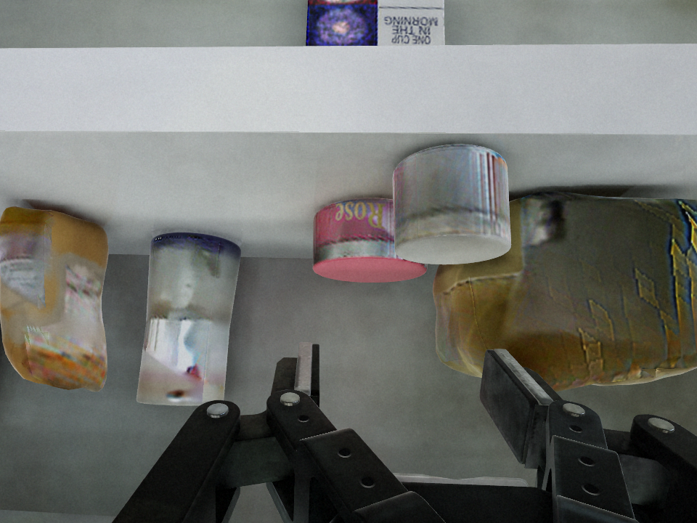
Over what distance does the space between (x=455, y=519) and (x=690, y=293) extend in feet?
0.59

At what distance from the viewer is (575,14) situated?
42.7 cm

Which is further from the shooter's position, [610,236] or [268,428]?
[610,236]

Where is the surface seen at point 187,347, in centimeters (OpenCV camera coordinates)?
(-10.6, 5.6, 28.3)

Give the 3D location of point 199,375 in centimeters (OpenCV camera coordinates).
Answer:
(-9.8, 7.4, 28.3)

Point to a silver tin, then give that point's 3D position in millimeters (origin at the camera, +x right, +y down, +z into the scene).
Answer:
[443,172], at (36, -34, 175)

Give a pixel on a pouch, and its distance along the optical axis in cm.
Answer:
(64, 277), 23.6 cm

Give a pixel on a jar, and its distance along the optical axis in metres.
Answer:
(190, 375), 0.280 metres

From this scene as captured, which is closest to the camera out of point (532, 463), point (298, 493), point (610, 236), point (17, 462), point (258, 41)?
point (298, 493)

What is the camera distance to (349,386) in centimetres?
34.3

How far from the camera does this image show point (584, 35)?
42.2cm

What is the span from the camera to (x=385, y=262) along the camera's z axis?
9.18 inches

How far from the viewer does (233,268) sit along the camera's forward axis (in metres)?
0.32

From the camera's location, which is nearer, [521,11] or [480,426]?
[480,426]

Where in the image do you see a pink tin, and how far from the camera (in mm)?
[327,221], 239 mm

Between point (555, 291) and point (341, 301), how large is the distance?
18.6 cm

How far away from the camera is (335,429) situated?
0.11 m

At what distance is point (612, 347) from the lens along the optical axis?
19.5cm

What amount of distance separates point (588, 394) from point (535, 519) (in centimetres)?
30.0

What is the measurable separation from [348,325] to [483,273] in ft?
0.54

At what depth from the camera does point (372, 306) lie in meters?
0.36
